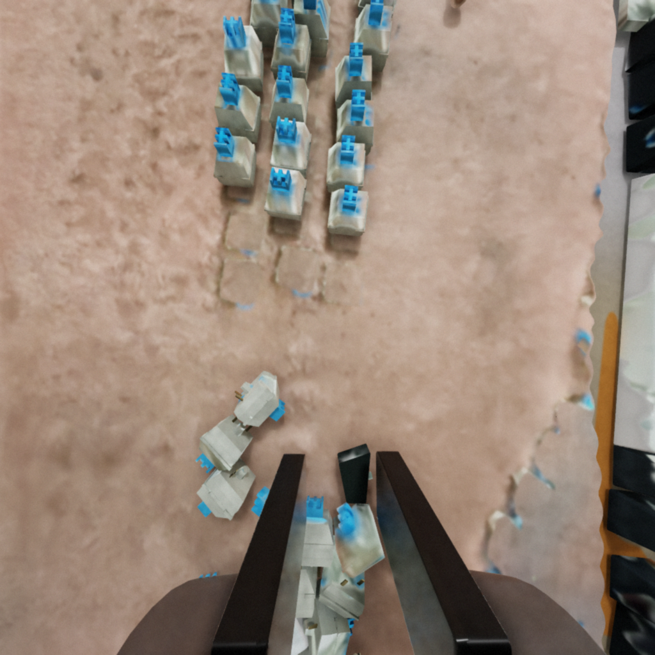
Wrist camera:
How far does the surface at (x=587, y=169) lie from the point of view of this shot, in m? Number only. 0.08
Depth reading at the switch near (x=265, y=396), in m? Number only. 0.06
What depth would a depth sensor at the camera report for the surface at (x=405, y=118), in m? Number only. 0.08
Camera-to-surface at (x=42, y=315) range, in m? Number only. 0.08
Can you estimate how far the surface at (x=529, y=148) is from the switch near (x=265, y=396), in m? Number only. 0.15
